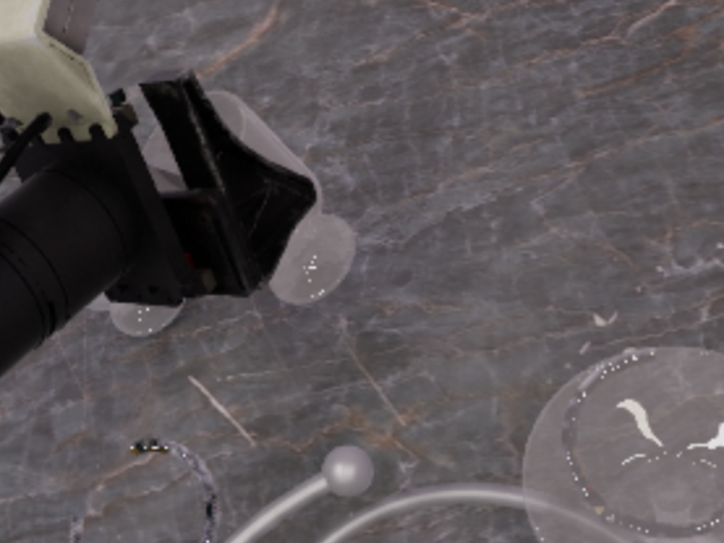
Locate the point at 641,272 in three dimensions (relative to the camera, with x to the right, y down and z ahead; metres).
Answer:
(0.147, 0.002, 0.545)

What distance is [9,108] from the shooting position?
1.313ft

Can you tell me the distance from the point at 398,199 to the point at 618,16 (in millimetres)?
178

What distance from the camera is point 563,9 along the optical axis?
26.10 inches

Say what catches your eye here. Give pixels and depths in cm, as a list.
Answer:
- clear wine glass (675, 442): 24.6 cm

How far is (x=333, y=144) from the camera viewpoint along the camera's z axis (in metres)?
0.662

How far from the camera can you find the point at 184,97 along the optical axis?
38.0 cm

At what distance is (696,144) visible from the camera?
1.897 ft

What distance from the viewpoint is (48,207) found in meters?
0.377

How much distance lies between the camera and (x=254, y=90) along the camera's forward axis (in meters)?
0.714

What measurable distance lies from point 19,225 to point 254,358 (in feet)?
0.796

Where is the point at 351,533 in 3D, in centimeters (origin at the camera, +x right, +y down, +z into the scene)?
(-0.3, 7.6, 28.0)

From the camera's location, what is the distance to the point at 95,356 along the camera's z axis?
0.628 metres
